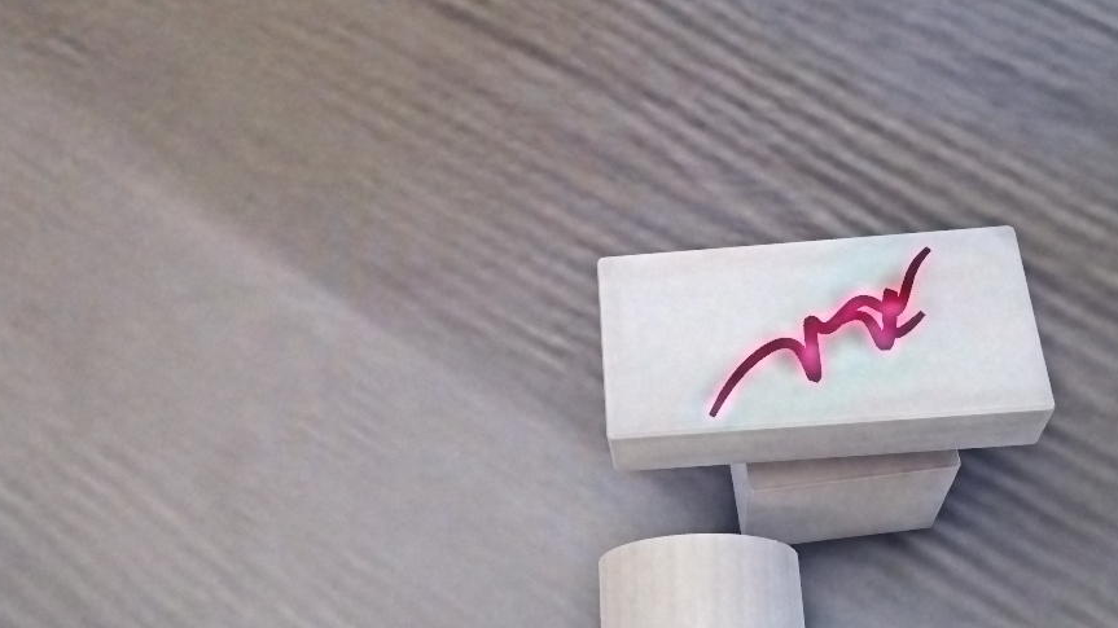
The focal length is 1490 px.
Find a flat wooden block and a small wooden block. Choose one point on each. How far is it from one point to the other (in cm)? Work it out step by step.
Flat wooden block: at (842, 377), depth ~ 20.5 cm
Small wooden block: at (815, 514), depth ~ 22.6 cm
Difference in the image plane ~ 2.4 cm
Depth difference = 22.6 - 20.5 = 2.1 cm
Total distance = sqrt(difference in the image plane**2 + depth difference**2) = sqrt(2.4**2 + 2.1**2) = 3.2 cm
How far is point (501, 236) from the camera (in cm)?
27.4
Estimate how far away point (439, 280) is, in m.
0.270
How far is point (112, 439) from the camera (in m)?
0.261
